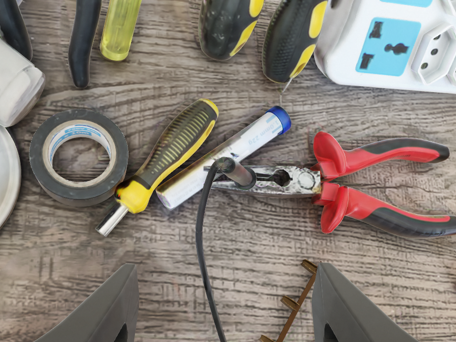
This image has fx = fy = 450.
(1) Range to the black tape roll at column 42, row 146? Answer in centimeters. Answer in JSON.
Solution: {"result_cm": 22.9}
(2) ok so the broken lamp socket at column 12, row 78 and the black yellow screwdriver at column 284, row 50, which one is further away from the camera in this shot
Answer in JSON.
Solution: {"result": "black yellow screwdriver"}
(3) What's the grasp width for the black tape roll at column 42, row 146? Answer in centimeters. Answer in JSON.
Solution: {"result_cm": 4.9}
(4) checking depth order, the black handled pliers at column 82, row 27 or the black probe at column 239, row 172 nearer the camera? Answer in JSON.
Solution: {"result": "black probe"}
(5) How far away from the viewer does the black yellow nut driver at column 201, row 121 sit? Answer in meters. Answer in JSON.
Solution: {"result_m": 0.250}
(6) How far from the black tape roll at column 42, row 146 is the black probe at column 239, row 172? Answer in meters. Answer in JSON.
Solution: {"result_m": 0.111}
